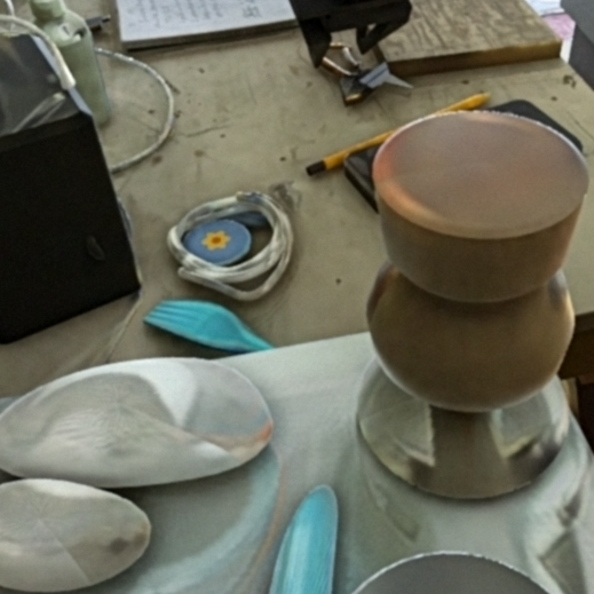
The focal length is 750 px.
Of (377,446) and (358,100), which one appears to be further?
(358,100)

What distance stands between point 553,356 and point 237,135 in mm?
384

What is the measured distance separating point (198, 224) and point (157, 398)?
21.7cm

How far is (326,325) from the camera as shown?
44.2 centimetres

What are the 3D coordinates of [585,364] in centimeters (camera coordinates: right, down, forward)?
(18.1, 4.1, 45.4)

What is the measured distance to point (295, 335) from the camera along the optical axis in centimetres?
43.9

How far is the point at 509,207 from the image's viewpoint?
21.7cm

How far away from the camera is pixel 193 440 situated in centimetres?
29.7

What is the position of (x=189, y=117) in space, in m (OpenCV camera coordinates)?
(-0.084, -0.146, 0.608)

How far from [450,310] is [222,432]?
107 millimetres

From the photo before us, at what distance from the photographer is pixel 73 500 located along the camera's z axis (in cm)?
28.4

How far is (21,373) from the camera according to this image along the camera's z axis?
1.432 feet

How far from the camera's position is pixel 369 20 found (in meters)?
0.558

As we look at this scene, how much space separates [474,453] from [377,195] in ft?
0.400

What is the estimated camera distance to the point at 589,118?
57.0 centimetres

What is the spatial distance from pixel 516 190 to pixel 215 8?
576 mm

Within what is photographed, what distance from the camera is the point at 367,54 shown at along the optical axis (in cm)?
66.2

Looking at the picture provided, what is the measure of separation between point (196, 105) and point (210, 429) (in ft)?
1.260

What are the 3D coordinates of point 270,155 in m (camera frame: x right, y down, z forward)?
(-0.018, -0.108, 0.564)
